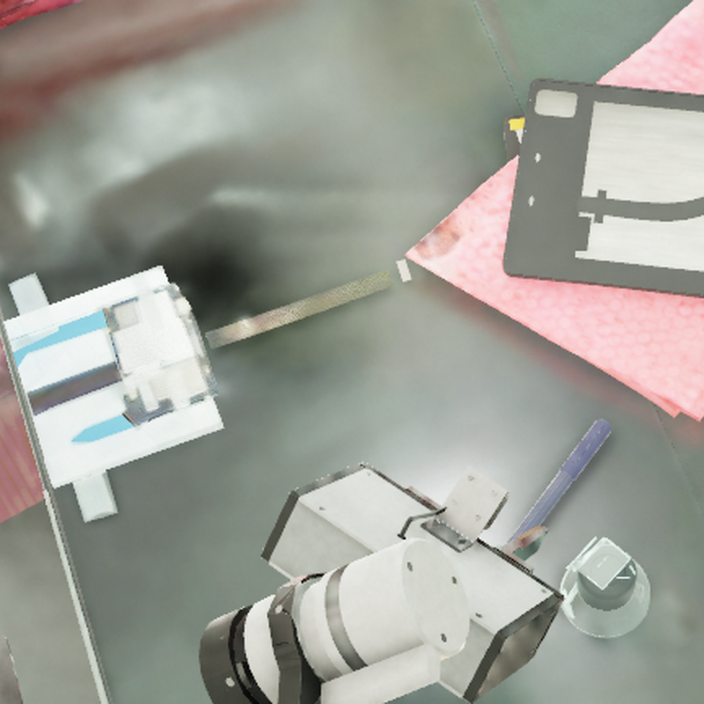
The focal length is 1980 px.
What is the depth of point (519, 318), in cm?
130.1
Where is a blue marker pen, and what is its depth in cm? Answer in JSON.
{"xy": [595, 434], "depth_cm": 126.9}
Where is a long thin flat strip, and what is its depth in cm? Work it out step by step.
Location: (255, 328)
Edges: (208, 341), (390, 278)
Size in pixels = √((390 - 208)² + (341 - 278)²) = 193 px
True size ≈ 12.9 cm
Depth = focal length × true size / size in pixels = 1980 × 12.9 / 193 = 132.3 cm
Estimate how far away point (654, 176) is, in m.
1.348
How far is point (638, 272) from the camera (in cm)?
131.2
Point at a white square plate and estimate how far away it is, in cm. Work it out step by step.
Location: (132, 377)
Edges: (29, 404), (203, 342)
Size in pixels = √((203 - 29)² + (404 - 342)²) = 185 px
True size ≈ 11.9 cm
Depth = focal length × true size / size in pixels = 1980 × 11.9 / 185 = 127.4 cm
